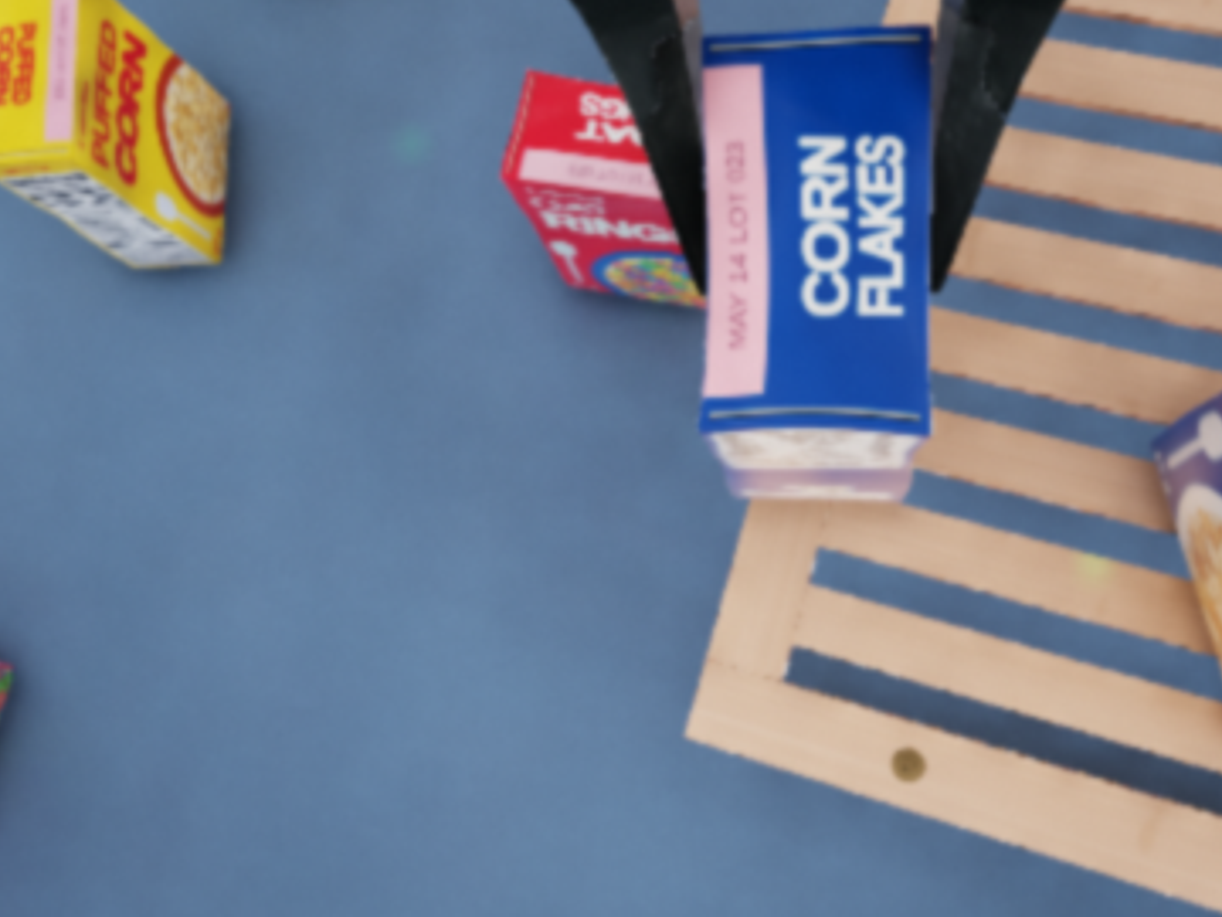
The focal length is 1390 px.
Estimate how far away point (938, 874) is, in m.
0.495
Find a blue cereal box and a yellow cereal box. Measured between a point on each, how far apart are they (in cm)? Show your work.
Blue cereal box: pixel (860, 188), depth ≈ 23.5 cm
Yellow cereal box: pixel (72, 151), depth ≈ 49.2 cm
Gap in the image plane ≈ 21.7 cm
Depth gap = 49.2 − 23.5 = 25.7 cm
Straight-line distance = √(gap in the image plane² + depth gap²) = √(21.7² + 25.7²) = 33.6 cm
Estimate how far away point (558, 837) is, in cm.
52.8
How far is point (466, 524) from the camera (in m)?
0.561
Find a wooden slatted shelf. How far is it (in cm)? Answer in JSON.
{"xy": [955, 657], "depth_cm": 35.0}
